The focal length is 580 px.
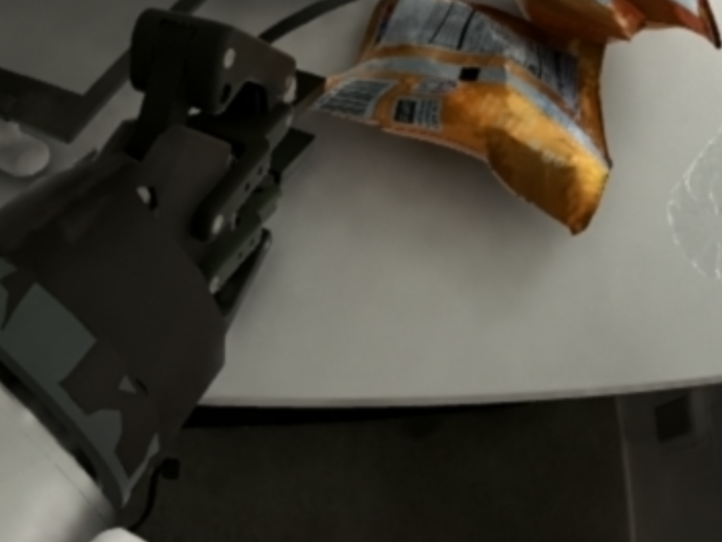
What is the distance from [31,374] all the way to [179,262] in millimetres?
44

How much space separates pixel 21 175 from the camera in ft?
0.80

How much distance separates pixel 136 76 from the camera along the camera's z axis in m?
0.14

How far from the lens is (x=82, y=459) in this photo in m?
0.10

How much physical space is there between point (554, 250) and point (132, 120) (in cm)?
18.9

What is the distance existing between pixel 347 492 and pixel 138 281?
862 mm

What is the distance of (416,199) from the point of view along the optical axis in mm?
257

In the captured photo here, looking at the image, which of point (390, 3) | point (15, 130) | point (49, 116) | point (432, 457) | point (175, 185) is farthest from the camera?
point (432, 457)

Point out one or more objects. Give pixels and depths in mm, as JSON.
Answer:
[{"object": "orange snack bag", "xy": [473, 82], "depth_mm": 233}]

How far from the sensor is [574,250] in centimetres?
25.1

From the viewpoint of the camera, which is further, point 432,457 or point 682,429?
point 432,457

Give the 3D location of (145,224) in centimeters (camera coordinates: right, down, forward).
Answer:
(-4.8, -1.0, 12.1)

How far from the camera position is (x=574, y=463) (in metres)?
0.93

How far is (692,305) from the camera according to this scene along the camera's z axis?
0.800 feet

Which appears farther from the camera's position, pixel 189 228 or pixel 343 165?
pixel 343 165

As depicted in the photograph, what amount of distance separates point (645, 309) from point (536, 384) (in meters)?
0.07

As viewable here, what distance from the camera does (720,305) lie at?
0.24 metres

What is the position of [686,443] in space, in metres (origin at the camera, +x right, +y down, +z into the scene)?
(0.471, 0.246, 0.713)
